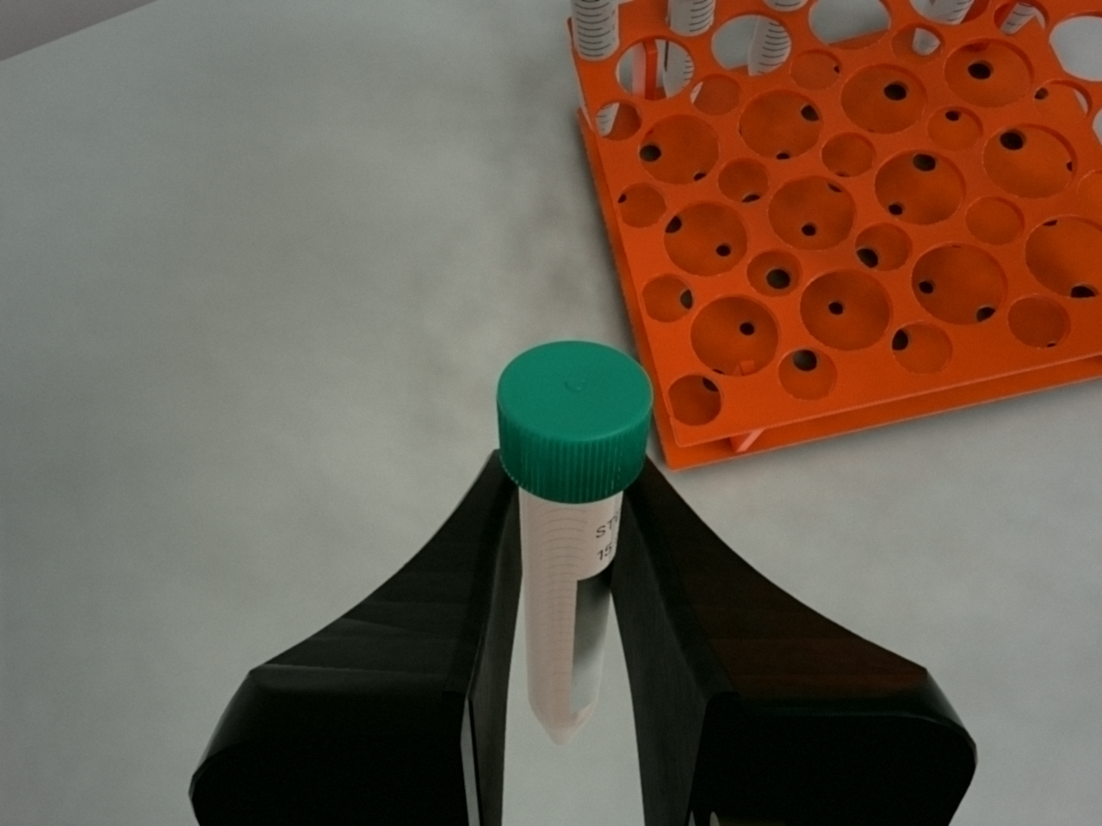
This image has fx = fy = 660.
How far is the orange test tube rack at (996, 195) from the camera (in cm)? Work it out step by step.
Real span ≈ 16.4 cm
Opposite edges: (610, 245), (1098, 137)
Span in pixels = √((1098 - 610)² + (245 - 137)²) = 500 px
Distance from the camera = focal length × real span / span in pixels = 660 × 16.4 / 500 = 21.6 cm
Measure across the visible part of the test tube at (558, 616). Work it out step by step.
Real span ≈ 1.6 cm
Opposite edges: (524, 615), (607, 618)
Span in pixels = √((607 - 524)² + (618 - 615)²) = 83 px
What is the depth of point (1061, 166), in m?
0.268
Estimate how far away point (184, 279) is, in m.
0.311
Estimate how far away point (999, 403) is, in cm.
25.5
